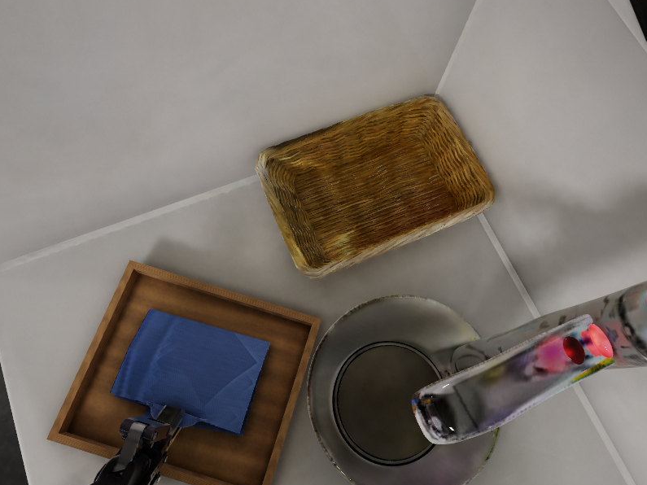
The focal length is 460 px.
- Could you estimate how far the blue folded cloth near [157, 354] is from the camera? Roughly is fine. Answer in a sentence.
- The blue folded cloth near [157, 354] lies at roughly 48cm from the camera.
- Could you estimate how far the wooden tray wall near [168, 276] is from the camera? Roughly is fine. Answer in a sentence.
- The wooden tray wall near [168, 276] lies at roughly 51cm from the camera.
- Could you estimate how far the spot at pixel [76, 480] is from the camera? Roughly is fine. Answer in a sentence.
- The spot at pixel [76, 480] lies at roughly 47cm from the camera.
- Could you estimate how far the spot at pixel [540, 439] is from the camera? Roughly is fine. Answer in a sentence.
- The spot at pixel [540, 439] lies at roughly 50cm from the camera.
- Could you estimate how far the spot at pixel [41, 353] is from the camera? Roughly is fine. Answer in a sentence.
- The spot at pixel [41, 353] lies at roughly 51cm from the camera.
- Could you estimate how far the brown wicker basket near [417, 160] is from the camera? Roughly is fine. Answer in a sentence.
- The brown wicker basket near [417, 160] lies at roughly 60cm from the camera.
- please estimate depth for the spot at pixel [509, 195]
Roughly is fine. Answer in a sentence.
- The depth at the spot at pixel [509, 195] is 52cm.
